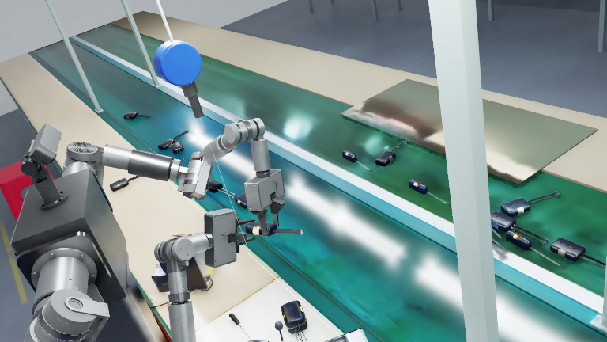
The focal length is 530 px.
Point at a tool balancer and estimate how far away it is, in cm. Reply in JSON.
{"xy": [182, 67], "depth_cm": 82.1}
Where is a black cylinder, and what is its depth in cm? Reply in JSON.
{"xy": [193, 100], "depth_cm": 85.8}
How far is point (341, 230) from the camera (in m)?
1.96
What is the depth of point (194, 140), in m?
2.97
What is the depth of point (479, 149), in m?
0.77
